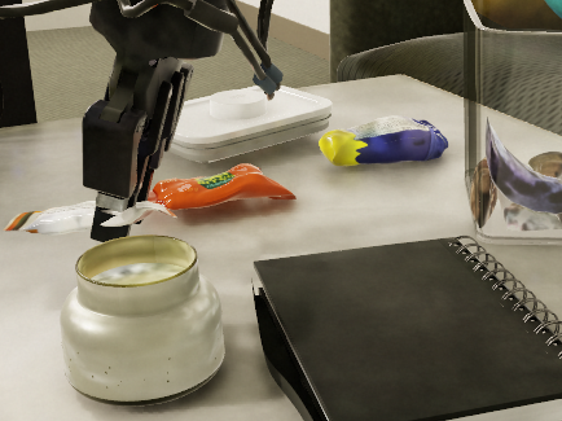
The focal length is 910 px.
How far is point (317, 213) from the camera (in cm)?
68.1
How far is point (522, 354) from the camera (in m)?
0.457
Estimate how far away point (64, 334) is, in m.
0.445
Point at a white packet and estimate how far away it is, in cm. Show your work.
Pixel: (52, 218)
Edges: (4, 230), (94, 215)
Size in the image = sqrt((94 - 4)**2 + (230 - 215)**2) = 91 px
True size ~ 5.8 cm
Depth = focal length * true size / size in the image = 910 * 5.8 / 91 = 58.0 cm
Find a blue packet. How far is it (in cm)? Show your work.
Pixel: (395, 144)
Edges: (318, 144), (443, 136)
Size in the image = sqrt((443 - 318)**2 + (144 - 136)**2) = 125 px
True size ~ 11.2 cm
Depth = focal length * true size / size in the image = 910 * 11.2 / 125 = 81.5 cm
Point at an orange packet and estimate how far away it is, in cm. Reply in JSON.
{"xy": [196, 188], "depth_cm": 66.1}
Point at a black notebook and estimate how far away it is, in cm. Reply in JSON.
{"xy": [435, 324], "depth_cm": 48.3}
